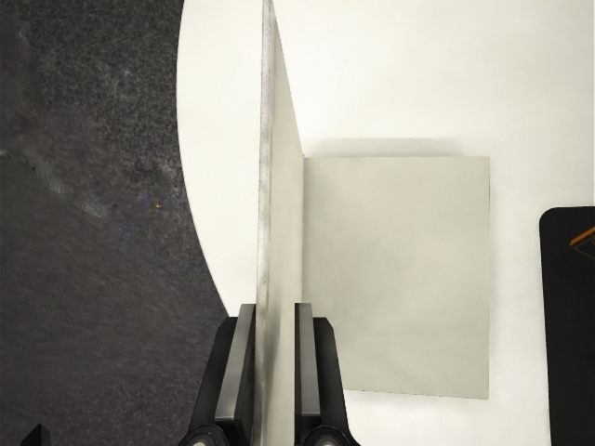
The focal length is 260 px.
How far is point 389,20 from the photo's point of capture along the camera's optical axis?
0.953 ft

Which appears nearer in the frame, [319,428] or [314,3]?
[319,428]

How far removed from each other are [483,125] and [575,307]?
0.693ft

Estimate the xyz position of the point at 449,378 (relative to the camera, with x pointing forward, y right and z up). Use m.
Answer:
(0.245, 0.144, -0.148)

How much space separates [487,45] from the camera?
11.06 inches

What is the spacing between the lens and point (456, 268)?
0.807 feet

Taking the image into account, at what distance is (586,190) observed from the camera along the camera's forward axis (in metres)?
0.27

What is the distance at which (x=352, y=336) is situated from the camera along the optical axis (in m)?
0.25

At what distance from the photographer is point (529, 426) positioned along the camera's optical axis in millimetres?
272

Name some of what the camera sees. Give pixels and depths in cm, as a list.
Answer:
- white book (394, 248): 25.2 cm

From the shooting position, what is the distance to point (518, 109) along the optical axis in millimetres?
277

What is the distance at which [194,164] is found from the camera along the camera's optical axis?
308mm

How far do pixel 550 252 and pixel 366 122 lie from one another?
0.24 m

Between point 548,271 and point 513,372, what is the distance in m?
0.11

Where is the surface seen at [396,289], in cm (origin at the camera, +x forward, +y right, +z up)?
(25.1, 9.6, -6.4)

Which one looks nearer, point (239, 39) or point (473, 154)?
point (473, 154)

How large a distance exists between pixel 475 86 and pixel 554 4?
0.12 meters
